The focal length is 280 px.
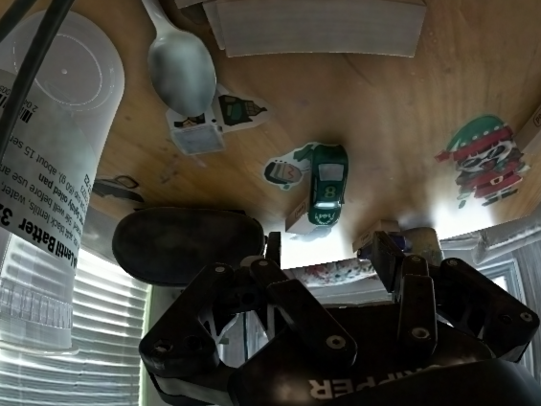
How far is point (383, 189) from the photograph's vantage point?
0.235m

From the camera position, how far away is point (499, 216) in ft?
0.933

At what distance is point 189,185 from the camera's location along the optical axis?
0.775ft

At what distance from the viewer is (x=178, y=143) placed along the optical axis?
0.187 m

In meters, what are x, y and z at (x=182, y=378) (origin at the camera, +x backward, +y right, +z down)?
(-0.067, -0.026, 0.051)

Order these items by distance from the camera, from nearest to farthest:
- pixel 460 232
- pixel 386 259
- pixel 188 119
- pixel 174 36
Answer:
pixel 174 36, pixel 386 259, pixel 188 119, pixel 460 232

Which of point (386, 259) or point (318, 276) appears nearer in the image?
point (386, 259)

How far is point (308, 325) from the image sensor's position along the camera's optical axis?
75mm

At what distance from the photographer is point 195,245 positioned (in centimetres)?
23.0

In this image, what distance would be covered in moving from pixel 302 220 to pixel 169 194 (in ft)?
0.417

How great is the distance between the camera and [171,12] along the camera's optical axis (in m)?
0.103

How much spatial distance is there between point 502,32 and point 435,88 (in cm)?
5.6

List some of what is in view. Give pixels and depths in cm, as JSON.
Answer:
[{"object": "spoon", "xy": [189, 78], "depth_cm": 13.0}, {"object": "green toy car", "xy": [326, 196], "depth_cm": 19.5}, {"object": "wooden block", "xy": [320, 25], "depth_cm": 8.4}]

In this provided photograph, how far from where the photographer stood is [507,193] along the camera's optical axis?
0.764 feet

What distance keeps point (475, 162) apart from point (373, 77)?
0.447 ft

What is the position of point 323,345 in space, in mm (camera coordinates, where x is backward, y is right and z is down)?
(-67, 14, 38)

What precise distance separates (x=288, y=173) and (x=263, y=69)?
3.86 inches

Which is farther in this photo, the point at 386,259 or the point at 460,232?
the point at 460,232
